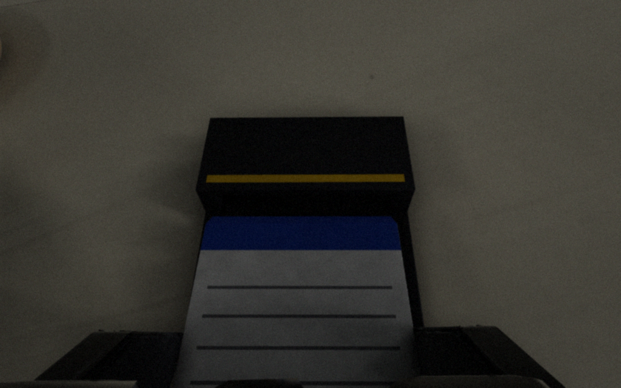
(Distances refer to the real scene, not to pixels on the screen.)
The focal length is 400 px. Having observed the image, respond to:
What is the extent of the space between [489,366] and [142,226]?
12.3 centimetres

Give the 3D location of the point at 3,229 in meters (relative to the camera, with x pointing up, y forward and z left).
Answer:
(-0.013, 0.145, 0.112)

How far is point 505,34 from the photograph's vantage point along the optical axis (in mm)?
203

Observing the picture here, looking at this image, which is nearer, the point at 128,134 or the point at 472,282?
the point at 472,282

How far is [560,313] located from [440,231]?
0.04 meters

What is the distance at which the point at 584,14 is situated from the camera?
211mm

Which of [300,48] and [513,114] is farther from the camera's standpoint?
[300,48]

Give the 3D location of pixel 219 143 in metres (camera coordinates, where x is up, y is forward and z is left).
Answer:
(0.018, 0.138, 0.032)

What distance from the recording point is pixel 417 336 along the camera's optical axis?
0.316ft

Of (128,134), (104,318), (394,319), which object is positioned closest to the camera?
(394,319)

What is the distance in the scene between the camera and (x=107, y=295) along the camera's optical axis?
0.13 m

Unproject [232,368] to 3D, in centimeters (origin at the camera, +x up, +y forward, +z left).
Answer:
(-4.2, 9.5, 1.9)

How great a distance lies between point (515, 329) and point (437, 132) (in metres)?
0.08

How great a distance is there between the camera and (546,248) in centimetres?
13.7

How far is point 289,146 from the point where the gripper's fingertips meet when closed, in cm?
6.4

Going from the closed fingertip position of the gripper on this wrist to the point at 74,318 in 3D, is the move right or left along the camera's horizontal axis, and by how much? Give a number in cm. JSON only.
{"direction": "left", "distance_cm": 7.2}

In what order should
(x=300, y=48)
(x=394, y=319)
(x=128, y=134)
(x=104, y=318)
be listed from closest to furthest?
(x=394, y=319) < (x=104, y=318) < (x=128, y=134) < (x=300, y=48)

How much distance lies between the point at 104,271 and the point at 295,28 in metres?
0.15

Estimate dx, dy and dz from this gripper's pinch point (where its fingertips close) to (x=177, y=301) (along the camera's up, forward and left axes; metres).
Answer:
(0.003, 0.027, 0.040)

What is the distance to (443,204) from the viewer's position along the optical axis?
148mm

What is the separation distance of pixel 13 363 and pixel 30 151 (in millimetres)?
87

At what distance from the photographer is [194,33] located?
0.684 feet

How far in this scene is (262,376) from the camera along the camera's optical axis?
0.09 meters

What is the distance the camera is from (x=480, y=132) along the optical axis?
16.7 cm

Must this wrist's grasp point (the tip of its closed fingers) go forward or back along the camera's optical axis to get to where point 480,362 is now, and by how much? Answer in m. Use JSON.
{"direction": "back", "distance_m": 0.041}

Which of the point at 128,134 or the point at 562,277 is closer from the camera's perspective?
the point at 562,277

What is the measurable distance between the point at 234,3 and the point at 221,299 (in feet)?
0.59
